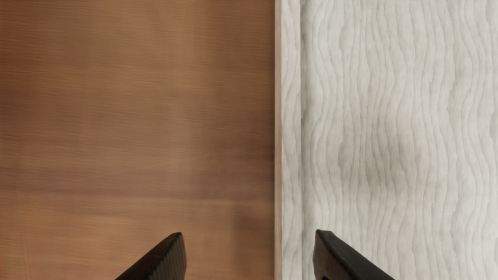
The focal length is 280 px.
shift to point the gripper at point 228,121:
Left: 1.1 centimeters, up: 1.9 centimeters
shift to point the gripper at point 75,34:
Left: 10.0 centimeters, up: 6.4 centimeters
shift to point the gripper at point 46,138:
Left: 11.4 centimeters, up: 1.0 centimeters
fingertip plane to point 46,138:
7.4 centimeters
distance from camera to point 228,121:
15.7 centimeters
point 75,34 depth:
16.3 centimeters
